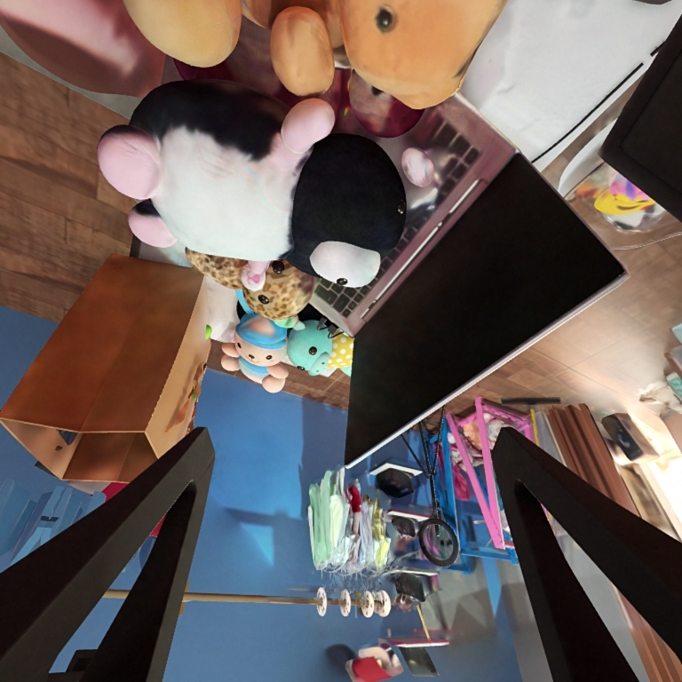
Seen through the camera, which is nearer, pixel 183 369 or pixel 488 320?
pixel 488 320

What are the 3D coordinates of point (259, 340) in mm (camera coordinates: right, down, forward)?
(-143, -1, 608)

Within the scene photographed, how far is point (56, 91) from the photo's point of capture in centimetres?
103.6

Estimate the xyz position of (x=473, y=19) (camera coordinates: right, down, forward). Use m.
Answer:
(0.076, -0.184, 0.198)

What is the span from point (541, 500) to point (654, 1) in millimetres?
523

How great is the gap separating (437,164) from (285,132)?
0.203 metres

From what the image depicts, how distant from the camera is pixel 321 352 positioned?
63.1 centimetres

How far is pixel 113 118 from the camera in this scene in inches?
42.93

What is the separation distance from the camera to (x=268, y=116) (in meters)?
0.257

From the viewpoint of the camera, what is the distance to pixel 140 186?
0.244 metres

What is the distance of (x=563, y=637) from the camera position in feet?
0.261

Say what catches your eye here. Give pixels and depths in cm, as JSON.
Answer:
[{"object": "brown paper gift bag", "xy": [121, 335], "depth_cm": 50.5}]

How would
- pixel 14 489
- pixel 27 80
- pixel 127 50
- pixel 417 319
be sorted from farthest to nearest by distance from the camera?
pixel 14 489 > pixel 27 80 > pixel 127 50 > pixel 417 319

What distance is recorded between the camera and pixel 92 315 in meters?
0.501

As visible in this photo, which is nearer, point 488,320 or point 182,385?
point 488,320

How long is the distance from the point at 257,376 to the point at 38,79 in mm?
1148

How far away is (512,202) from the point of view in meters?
0.319

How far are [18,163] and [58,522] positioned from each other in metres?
1.228
